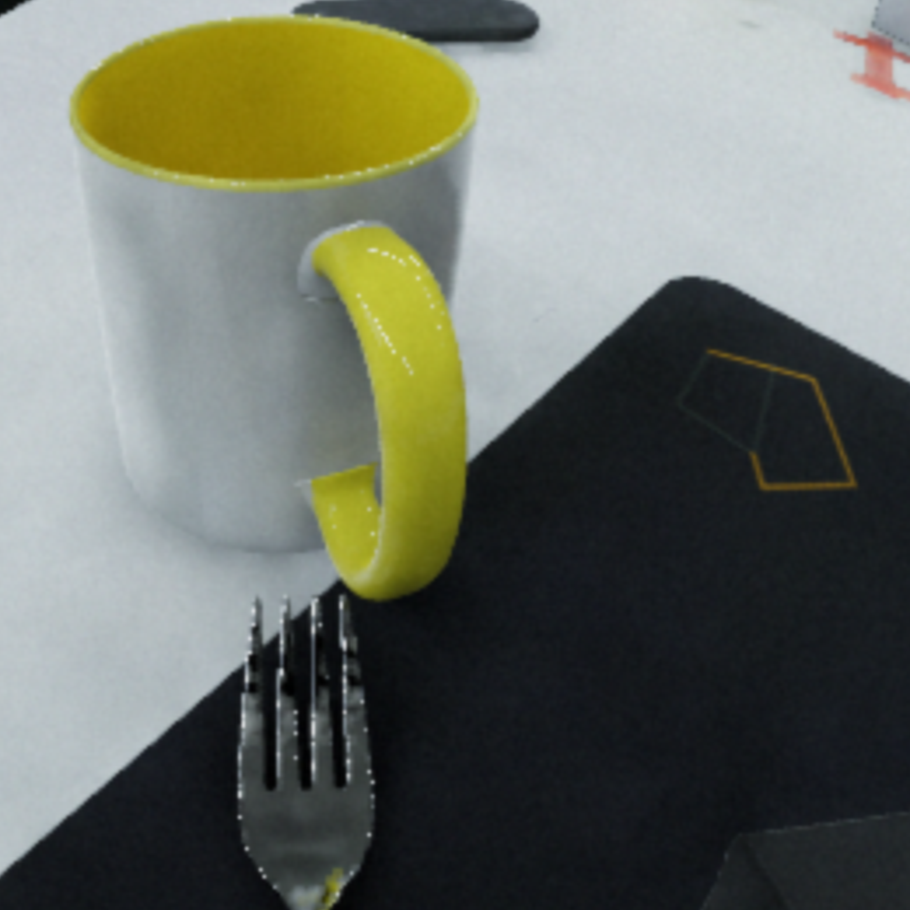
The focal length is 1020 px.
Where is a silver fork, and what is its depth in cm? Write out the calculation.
Pixel: (295, 841)
Edges: (238, 803), (373, 803)
Size in the image = 373 - 238 = 135 px
Real size ~ 2.5 cm
Depth = focal length * real size / size in the image = 1020 * 2.5 / 135 = 18.9 cm
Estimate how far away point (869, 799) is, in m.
0.189
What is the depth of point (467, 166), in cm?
18.4
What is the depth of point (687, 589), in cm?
22.6
